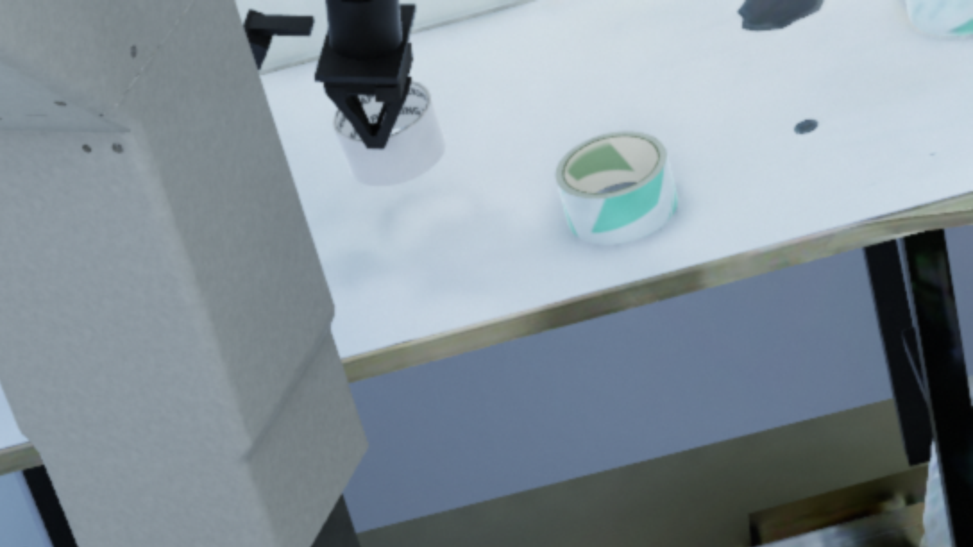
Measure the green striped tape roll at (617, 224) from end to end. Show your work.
Actual size ≈ 9.1 cm
Edge pixels: (561, 201), (672, 173)
Size in the image = √((672 - 561)² + (201 - 173)²) = 114 px
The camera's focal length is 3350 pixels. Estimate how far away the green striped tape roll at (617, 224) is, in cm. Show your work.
Depth = focal length × actual size / size in the image = 3350 × 9.1 / 114 = 267.4 cm
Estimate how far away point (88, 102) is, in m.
2.020
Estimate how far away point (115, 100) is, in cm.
204.2
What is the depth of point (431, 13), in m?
2.996
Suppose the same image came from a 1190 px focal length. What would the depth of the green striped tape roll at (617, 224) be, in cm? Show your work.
Depth = focal length × actual size / size in the image = 1190 × 9.1 / 114 = 95.0 cm
